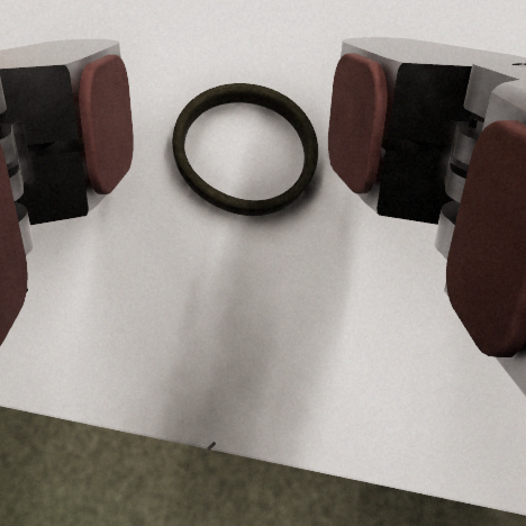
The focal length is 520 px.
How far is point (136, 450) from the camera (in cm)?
70.7
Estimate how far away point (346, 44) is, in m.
0.131
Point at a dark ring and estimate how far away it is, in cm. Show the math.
Position in the image: (201, 103)
Edges: (173, 149), (317, 149)
Apparent size = 317 - 173 = 144 px
Real size ≈ 4.6 cm
Distance = focal length · real size / apparent size = 520 · 4.6 / 144 = 16.6 cm
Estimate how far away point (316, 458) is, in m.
0.158
